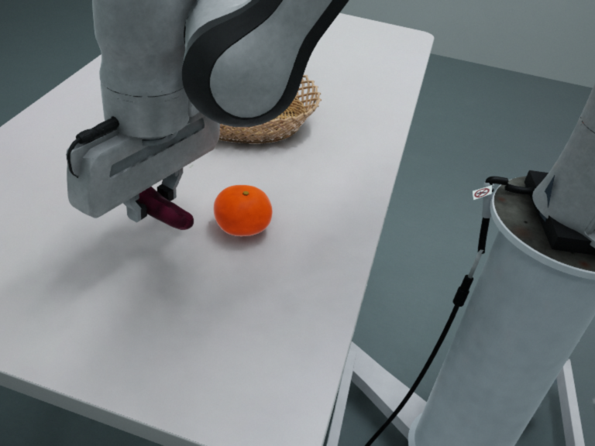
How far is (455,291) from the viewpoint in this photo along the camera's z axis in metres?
1.841

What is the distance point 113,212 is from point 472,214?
1.652m

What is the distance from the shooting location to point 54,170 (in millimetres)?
832

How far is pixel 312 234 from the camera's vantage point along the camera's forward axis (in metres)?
0.787

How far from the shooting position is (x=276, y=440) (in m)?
0.546

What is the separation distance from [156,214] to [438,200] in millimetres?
1690

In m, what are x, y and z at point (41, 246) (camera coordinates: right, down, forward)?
(-0.306, 0.028, 0.709)

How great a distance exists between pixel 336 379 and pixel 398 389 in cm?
85.0

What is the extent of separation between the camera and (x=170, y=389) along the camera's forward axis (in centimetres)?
57.5

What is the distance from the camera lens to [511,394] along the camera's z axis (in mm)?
1024

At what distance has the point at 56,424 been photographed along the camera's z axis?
1.341 metres

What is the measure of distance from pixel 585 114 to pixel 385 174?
0.942 feet

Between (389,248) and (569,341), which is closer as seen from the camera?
(569,341)

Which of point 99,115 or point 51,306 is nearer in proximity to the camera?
point 51,306

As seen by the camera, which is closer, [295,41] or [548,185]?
[295,41]

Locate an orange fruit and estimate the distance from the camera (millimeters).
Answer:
(233,216), 730 millimeters

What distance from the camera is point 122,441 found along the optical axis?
132.7 cm

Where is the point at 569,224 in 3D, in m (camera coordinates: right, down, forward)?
(0.384, 0.003, 0.845)
